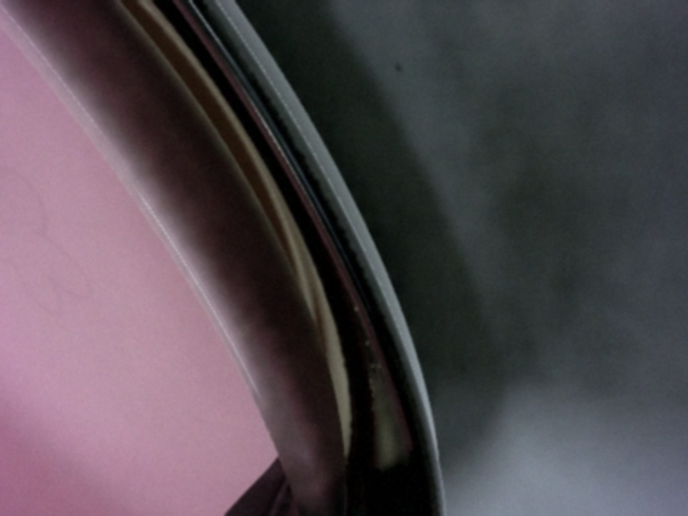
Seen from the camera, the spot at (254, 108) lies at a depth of 0.087 m.
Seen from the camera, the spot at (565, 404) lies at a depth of 0.139 m.
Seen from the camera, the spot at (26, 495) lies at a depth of 0.239 m.
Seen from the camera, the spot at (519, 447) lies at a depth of 0.153 m.
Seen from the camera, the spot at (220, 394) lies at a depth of 0.167 m.
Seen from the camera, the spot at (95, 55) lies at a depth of 0.094 m.
